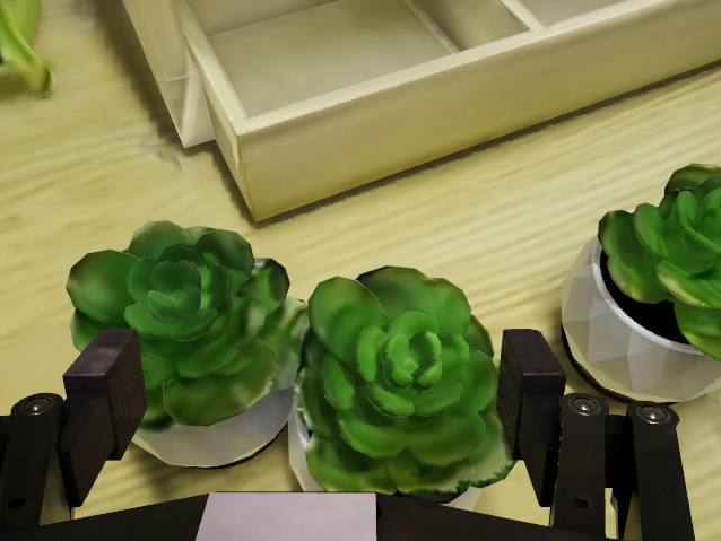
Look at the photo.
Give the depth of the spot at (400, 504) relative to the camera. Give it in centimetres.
~8.1cm.
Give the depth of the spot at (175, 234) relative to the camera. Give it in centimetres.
~20.2cm.
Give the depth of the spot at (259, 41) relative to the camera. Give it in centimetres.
~34.3cm.
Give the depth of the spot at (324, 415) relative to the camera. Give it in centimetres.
~18.0cm.
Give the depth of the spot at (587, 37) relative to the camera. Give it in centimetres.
~28.3cm.
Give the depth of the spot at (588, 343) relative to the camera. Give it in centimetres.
~22.4cm.
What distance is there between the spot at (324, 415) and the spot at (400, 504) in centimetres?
~10.1cm.
